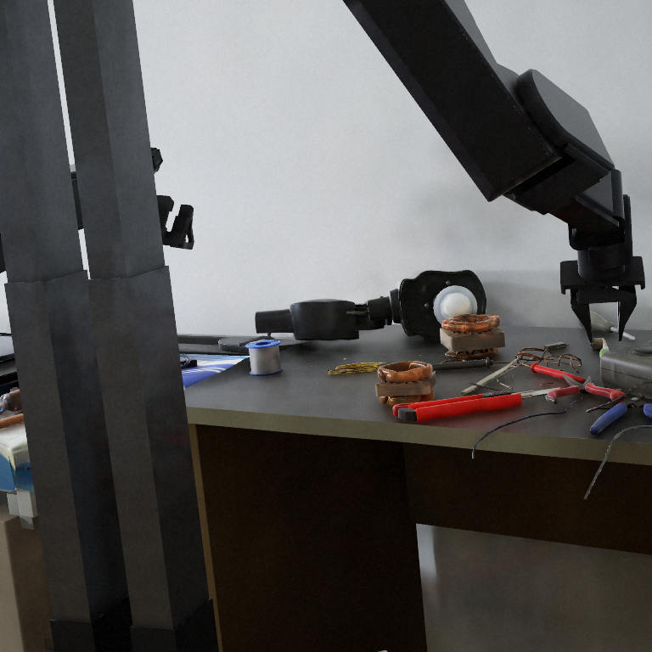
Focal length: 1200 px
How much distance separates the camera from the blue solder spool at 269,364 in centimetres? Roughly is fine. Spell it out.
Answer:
one hundred sixty-eight centimetres
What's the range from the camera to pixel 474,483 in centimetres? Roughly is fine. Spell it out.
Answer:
one hundred ninety-one centimetres
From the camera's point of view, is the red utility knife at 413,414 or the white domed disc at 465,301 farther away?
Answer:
the white domed disc
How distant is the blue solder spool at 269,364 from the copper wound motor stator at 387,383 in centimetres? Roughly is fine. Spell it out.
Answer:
twenty-eight centimetres
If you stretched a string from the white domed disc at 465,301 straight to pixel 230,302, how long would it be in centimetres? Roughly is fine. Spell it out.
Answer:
sixty-two centimetres
